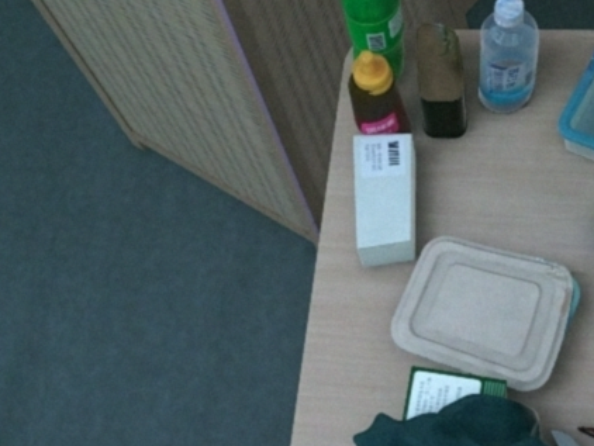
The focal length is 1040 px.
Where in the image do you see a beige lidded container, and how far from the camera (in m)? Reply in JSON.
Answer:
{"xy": [483, 320], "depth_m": 1.028}

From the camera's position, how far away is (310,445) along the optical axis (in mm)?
1062

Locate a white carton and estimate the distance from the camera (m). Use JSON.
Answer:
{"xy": [389, 187], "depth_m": 1.100}

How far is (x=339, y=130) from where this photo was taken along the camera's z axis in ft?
3.948

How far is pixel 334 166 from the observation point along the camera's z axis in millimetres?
1186

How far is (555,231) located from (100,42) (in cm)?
86.9

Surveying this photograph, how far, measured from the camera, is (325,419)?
3.509 ft

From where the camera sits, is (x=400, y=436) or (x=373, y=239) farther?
(x=373, y=239)

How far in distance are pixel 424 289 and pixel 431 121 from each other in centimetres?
20.1

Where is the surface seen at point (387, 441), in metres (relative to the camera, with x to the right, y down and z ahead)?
(0.083, 0.200, 0.939)

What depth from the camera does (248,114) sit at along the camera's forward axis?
5.008 feet

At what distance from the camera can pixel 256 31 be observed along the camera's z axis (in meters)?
1.349

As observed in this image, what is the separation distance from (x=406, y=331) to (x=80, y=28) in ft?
2.902

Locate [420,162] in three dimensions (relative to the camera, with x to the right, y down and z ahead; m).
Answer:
(0.139, -0.068, 1.168)

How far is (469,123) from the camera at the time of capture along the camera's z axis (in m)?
1.176

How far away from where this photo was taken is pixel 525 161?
1145 mm

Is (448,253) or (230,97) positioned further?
(230,97)

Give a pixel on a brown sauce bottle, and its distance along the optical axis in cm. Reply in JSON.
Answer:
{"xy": [368, 73], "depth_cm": 106.5}

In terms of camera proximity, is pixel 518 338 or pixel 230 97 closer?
pixel 518 338

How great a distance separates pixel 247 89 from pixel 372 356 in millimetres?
488

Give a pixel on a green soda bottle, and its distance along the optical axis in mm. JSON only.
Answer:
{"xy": [370, 27], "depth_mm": 1101}
